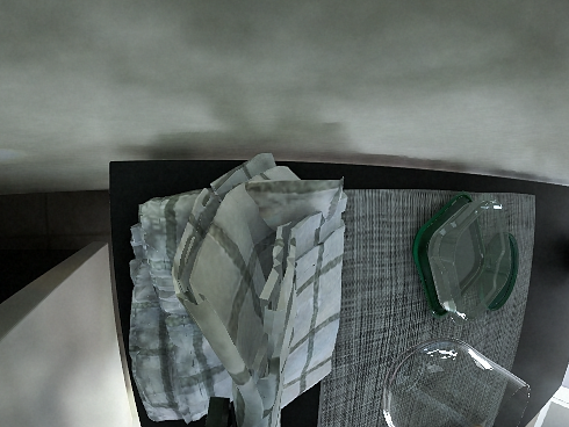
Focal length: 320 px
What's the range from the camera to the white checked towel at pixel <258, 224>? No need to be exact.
approximately 13 cm
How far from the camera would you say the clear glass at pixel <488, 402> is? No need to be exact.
approximately 14 cm
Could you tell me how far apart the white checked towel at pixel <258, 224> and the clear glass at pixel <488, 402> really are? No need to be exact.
approximately 18 cm
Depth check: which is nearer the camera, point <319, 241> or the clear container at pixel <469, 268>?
point <319, 241>
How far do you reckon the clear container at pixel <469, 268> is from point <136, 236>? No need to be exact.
approximately 27 cm
